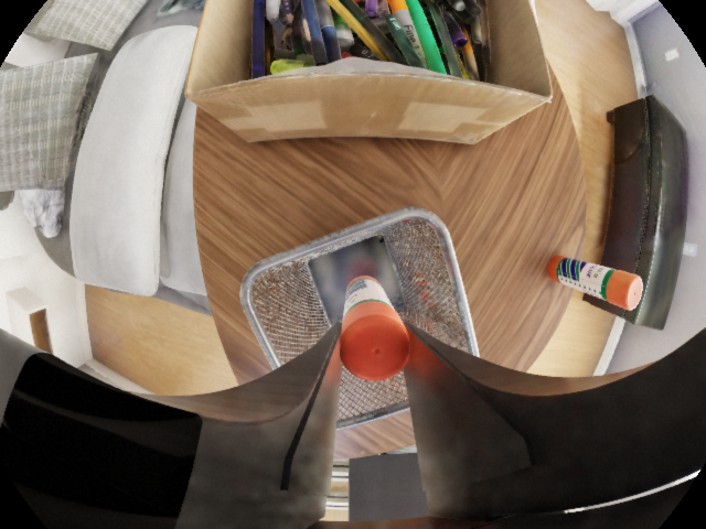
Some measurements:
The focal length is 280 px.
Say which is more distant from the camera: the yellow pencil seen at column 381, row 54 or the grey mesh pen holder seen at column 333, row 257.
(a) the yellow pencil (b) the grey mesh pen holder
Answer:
b
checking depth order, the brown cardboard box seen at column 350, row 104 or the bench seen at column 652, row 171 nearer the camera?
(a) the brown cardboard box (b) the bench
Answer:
a
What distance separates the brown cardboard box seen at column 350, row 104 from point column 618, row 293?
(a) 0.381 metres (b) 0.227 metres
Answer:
b
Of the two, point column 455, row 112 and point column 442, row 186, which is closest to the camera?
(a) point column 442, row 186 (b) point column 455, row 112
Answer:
b
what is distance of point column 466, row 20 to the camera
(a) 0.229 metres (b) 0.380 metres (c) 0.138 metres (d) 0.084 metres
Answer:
c
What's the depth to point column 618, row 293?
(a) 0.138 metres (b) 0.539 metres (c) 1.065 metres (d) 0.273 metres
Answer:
a
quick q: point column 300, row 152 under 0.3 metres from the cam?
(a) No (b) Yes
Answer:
b
